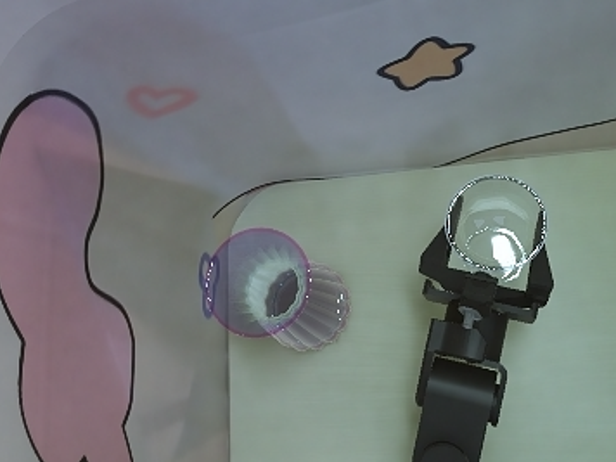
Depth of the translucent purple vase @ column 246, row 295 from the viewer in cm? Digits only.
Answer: 71.1
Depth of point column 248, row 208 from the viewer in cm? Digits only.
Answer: 90.5
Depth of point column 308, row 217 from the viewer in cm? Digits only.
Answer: 88.3
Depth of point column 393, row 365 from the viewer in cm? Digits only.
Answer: 82.0
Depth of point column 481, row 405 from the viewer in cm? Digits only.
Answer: 60.3
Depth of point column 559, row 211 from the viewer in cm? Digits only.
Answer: 81.2
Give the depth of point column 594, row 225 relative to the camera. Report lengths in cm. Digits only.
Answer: 79.9
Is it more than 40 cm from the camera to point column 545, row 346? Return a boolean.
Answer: True
